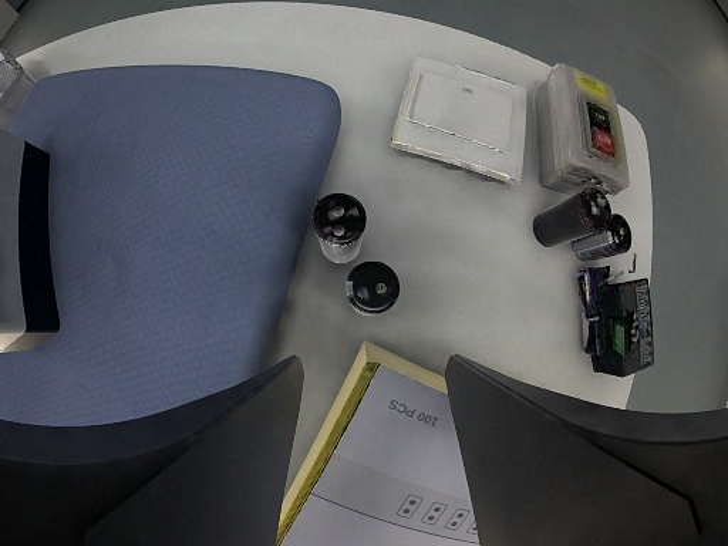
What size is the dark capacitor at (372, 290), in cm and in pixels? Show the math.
Actual size ≈ 2.7 cm
Edges: (372, 260), (372, 315)
Apparent size = 315 − 260 = 55 px
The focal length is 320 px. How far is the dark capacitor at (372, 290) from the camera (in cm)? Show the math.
Depth = focal length × actual size ÷ apparent size = 320 × 2.7 ÷ 55 = 15.7 cm
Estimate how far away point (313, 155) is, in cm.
17.7
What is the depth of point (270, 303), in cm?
17.1
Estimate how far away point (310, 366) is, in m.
0.202
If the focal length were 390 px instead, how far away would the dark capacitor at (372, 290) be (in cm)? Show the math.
Depth = focal length × actual size ÷ apparent size = 390 × 2.7 ÷ 55 = 19.1 cm
